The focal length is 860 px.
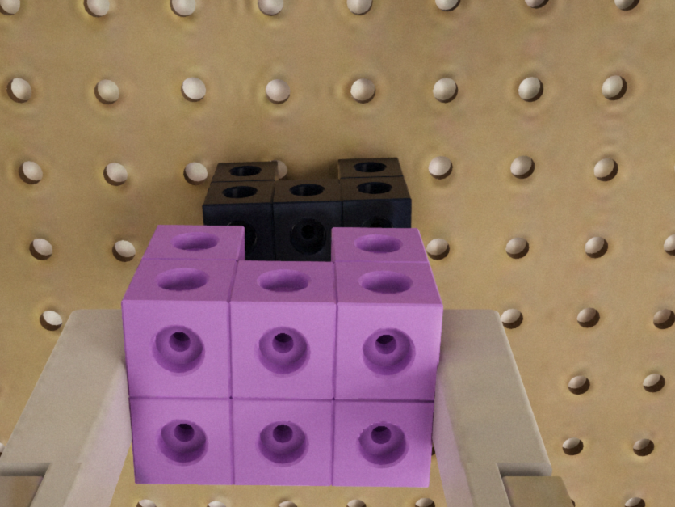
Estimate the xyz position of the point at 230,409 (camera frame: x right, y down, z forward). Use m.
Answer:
(-0.021, 0.030, 0.166)

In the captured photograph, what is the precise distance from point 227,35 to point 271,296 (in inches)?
4.57

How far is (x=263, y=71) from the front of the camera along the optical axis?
0.830ft

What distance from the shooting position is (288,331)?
0.535 feet

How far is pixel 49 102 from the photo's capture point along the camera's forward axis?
255 mm

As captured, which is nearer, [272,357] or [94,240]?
[272,357]

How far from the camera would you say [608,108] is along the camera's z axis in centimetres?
26.0

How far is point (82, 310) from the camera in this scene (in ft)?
0.598

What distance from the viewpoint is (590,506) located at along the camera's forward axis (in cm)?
31.5

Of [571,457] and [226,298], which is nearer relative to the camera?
[226,298]

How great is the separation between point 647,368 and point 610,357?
0.046 ft

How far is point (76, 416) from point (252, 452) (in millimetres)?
39

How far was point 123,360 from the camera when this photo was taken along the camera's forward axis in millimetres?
163

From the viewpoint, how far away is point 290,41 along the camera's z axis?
0.820 ft

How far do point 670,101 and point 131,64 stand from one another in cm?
16.1

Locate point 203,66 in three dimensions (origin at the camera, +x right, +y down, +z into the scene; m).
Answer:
(-0.039, -0.055, 0.252)

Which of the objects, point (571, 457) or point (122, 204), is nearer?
point (122, 204)
